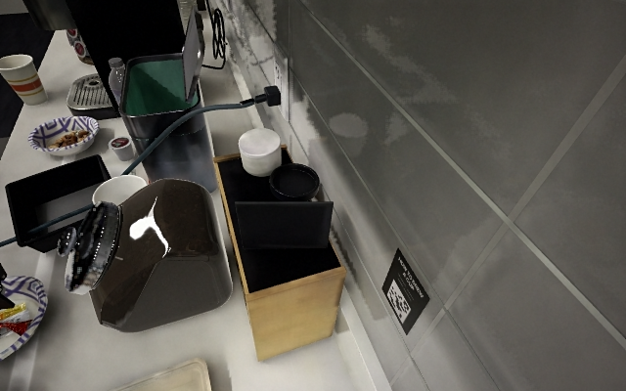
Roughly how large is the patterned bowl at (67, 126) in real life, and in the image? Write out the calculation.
Real size: about 15.1 cm
Opposite edges: (28, 136), (94, 136)
Size in the image = 94 - 28 = 66 px
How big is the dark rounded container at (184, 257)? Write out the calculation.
Real size: about 20.7 cm
Opposite edges: (135, 192), (172, 322)
Size in the image = sqrt((172 - 135)^2 + (322 - 192)^2) = 135 px
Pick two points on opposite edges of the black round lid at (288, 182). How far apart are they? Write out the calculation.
Real size: about 7.1 cm
Opposite edges: (269, 182), (319, 182)
Size in the image = 319 - 269 = 50 px
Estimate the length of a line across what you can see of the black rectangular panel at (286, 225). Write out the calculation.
Real size: about 10.4 cm
Opposite edges: (238, 225), (330, 225)
Size in the image = 330 - 238 = 92 px
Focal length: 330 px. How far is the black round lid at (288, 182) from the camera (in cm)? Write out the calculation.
Depth = focal length * real size / size in the image = 330 * 7.1 / 50 = 46.9 cm
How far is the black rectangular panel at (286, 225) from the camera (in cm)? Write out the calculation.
Depth = focal length * real size / size in the image = 330 * 10.4 / 92 = 37.3 cm
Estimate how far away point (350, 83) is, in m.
0.319
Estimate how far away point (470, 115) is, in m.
0.184
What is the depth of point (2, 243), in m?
0.600
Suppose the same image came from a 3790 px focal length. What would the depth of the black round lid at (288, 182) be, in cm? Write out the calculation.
Depth = focal length * real size / size in the image = 3790 * 7.1 / 50 = 538.2 cm
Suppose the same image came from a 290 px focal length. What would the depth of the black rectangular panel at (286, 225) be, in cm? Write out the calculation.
Depth = focal length * real size / size in the image = 290 * 10.4 / 92 = 32.8 cm
